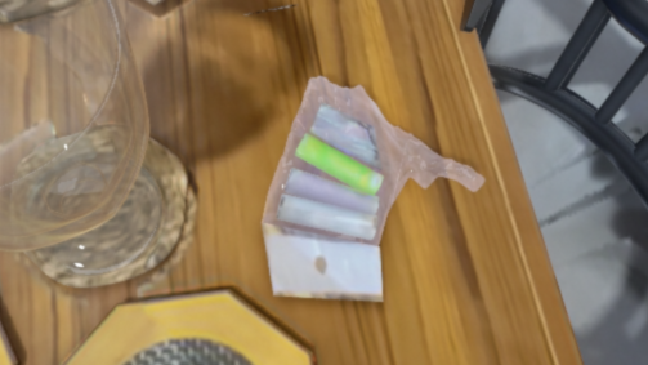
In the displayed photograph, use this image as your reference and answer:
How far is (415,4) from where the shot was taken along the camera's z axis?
0.365m

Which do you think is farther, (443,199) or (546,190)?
(546,190)

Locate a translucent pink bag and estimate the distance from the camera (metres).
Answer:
[333,187], 0.273 metres

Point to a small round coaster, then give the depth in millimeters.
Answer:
[174,190], 273 millimeters

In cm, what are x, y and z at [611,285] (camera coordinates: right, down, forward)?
(31.8, 11.4, 53.6)

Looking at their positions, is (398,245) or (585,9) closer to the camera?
(398,245)

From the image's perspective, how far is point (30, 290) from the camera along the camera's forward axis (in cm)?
24.6

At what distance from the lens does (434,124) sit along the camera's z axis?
0.333 metres

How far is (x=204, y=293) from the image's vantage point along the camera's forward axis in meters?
0.259

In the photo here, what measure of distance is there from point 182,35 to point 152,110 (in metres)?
0.057

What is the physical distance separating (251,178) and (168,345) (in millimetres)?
104

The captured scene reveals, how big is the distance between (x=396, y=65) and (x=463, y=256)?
0.459 feet

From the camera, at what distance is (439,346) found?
28.2 centimetres

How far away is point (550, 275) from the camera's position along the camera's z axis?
1.028ft

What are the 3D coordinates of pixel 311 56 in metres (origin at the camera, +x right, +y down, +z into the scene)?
(-0.009, -0.086, 0.330)

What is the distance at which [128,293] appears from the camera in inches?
10.08

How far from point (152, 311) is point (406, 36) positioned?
251mm

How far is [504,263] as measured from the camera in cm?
30.9

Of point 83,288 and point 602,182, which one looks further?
point 602,182
